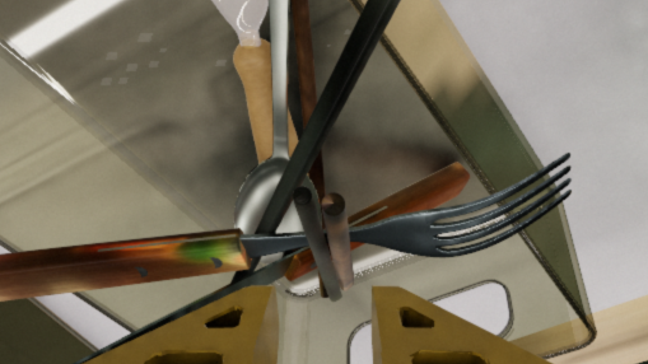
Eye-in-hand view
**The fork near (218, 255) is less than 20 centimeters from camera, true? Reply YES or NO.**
NO.

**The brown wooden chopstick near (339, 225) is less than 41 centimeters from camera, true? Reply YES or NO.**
YES.

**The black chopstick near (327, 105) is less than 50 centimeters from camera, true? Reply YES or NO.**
YES.

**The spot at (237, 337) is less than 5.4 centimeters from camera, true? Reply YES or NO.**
NO.

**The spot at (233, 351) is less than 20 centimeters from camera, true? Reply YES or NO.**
YES.

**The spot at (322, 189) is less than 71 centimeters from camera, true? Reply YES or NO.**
YES.

